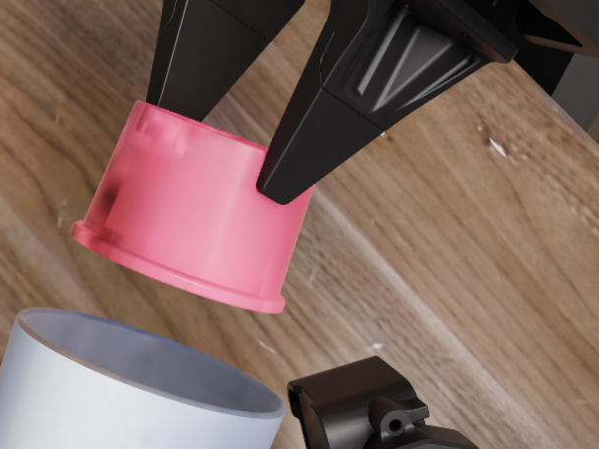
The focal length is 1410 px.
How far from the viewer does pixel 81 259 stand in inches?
23.84

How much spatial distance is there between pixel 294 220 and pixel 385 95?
0.05m

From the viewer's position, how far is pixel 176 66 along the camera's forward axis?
0.45 m

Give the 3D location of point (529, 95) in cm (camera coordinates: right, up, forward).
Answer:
(10.3, 5.8, 63.5)

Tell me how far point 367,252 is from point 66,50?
162mm

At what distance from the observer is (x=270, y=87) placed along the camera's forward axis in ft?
2.07

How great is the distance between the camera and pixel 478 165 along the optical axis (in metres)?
0.62

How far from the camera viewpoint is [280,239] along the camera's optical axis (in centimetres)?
41.0

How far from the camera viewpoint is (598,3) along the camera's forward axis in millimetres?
367

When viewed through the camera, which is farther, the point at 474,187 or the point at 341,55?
the point at 474,187

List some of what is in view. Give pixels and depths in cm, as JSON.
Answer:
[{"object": "small pink cup", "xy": [237, 254], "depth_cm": 40.1}]

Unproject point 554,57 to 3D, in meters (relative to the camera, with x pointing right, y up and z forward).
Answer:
(0.170, 0.112, 0.948)

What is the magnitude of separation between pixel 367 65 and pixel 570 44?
5.6 centimetres

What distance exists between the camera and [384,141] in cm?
62.6

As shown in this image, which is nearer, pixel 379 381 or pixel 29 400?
pixel 29 400

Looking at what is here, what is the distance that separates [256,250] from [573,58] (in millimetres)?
578

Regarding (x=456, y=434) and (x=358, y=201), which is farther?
(x=358, y=201)

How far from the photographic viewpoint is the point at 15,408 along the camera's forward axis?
1.316ft
